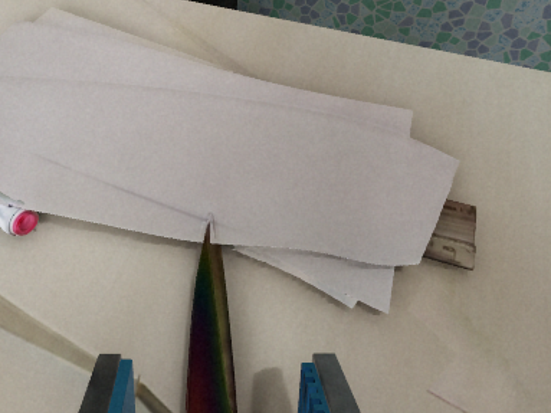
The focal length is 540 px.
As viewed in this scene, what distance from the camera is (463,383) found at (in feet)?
0.63

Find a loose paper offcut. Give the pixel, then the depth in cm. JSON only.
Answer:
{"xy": [95, 52], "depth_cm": 26.9}

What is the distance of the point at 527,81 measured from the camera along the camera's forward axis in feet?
0.97

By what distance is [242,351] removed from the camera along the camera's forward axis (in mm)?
188

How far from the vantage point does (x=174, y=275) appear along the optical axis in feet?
0.67

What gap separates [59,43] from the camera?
10.66 inches

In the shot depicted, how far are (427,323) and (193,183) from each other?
0.337ft

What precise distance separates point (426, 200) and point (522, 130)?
3.14 inches

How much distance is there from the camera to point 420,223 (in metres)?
0.22

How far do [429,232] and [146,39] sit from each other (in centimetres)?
17.2

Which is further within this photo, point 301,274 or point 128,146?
point 128,146

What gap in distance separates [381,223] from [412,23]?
1.24 m

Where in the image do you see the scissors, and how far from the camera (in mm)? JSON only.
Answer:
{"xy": [212, 386], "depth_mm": 167}

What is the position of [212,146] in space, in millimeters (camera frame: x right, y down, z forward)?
(-28, -26, 234)

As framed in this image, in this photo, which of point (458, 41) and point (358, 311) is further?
point (458, 41)

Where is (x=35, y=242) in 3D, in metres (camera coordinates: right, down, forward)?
(-0.095, 0.014, 0.205)

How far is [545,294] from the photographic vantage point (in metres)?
0.22

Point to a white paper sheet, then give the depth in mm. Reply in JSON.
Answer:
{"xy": [78, 25], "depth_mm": 283}

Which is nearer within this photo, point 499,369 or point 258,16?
point 499,369

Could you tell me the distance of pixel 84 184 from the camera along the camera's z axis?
0.21m
